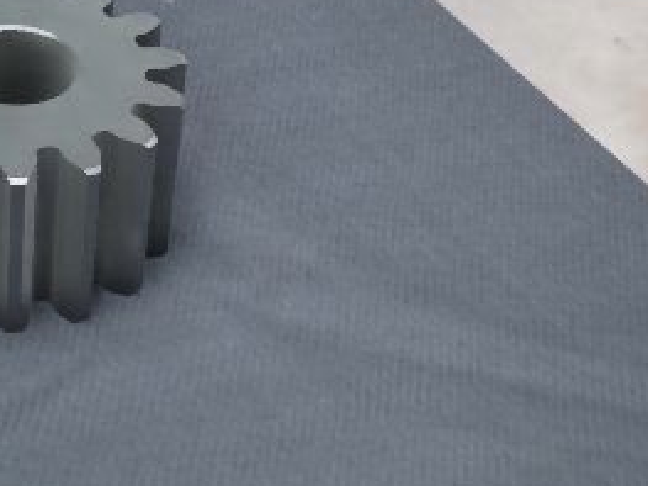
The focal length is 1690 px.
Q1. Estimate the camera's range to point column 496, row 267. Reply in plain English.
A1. Its depth is about 0.228 meters.

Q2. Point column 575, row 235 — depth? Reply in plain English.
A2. Roughly 0.235 meters.

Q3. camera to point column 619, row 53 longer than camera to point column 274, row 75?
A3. Yes.

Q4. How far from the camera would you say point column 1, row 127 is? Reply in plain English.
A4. The depth is 0.195 meters.

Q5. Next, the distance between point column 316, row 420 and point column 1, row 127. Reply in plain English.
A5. Around 0.051 meters.

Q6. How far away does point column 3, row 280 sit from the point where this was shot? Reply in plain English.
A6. Approximately 0.200 meters.

